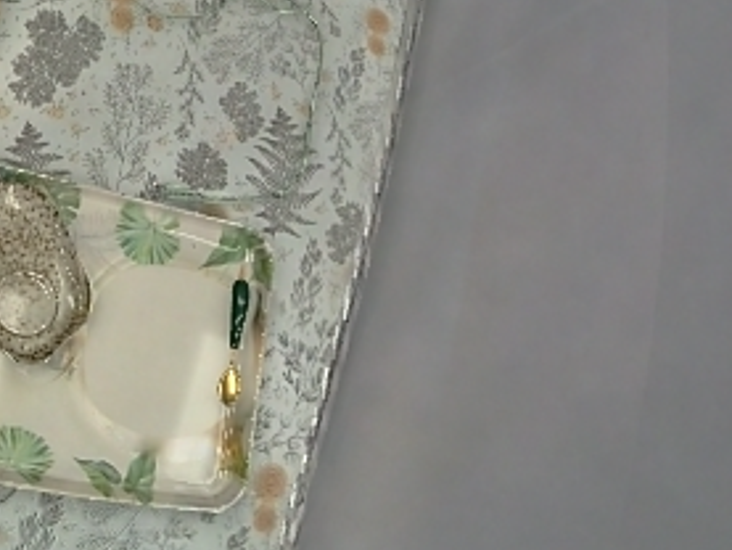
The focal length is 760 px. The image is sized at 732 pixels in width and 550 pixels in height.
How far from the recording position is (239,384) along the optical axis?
30.70 inches

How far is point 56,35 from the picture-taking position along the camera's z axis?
73.8 cm

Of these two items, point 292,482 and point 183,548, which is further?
point 292,482

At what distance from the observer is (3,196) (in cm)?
66.9

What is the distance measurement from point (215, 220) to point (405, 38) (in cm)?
43.5

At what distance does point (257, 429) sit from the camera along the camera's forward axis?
2.616ft

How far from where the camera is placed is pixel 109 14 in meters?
0.776

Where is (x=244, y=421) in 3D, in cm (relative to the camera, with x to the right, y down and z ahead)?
(-12.3, 15.3, 77.3)

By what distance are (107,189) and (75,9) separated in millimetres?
211

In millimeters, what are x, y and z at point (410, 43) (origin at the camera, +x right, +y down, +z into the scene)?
(70, -327, 1055)

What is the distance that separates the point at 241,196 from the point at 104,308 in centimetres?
20.4

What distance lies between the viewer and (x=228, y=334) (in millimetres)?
789

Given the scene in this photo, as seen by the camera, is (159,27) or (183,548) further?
(159,27)

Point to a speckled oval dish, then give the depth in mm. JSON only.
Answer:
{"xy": [14, 218], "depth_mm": 673}

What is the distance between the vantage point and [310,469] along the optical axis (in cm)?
84.6

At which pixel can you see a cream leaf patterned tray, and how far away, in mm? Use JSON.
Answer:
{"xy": [67, 413], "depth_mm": 681}

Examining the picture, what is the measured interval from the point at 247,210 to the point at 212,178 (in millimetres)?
52

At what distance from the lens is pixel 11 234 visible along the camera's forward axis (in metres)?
0.670
